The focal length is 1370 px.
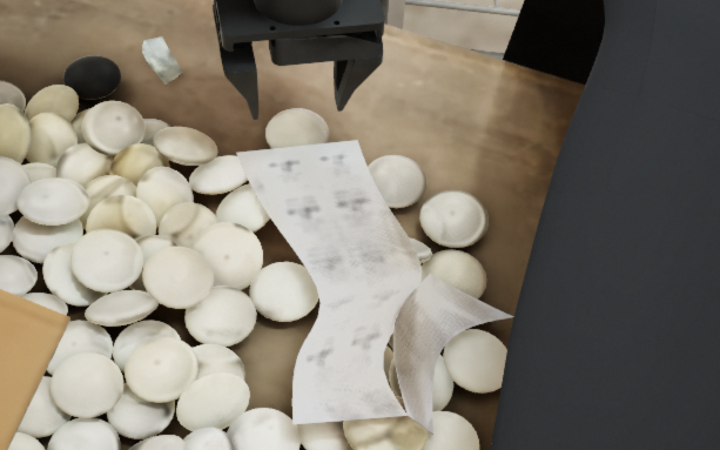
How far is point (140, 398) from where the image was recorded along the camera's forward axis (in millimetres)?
843

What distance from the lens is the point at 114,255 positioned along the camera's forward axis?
88.1 centimetres

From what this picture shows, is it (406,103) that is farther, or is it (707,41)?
(406,103)

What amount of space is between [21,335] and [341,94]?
30.5cm

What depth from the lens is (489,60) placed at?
3.418 ft

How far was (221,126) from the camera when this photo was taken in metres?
0.99

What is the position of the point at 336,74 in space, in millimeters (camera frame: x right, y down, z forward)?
(-16, -103, 934)

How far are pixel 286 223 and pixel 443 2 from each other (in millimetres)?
956

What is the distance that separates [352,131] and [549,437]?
0.45 metres

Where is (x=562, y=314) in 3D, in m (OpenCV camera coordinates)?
(0.093, 0.041, 0.626)

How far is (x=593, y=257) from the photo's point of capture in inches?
25.38

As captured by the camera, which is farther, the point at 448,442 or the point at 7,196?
the point at 7,196

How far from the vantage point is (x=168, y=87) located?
3.316ft

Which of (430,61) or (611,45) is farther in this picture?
(430,61)

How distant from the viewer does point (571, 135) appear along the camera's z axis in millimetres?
695

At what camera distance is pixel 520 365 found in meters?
0.61

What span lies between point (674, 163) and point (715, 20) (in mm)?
109

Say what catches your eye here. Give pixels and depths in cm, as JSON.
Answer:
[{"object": "loose white round tag", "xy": [280, 133], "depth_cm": 96.9}, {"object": "torn label scrap", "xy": [156, 47], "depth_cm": 103.2}, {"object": "white label strip", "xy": [376, 249], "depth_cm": 89.0}, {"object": "white round disc", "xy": [217, 403], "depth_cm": 82.5}]
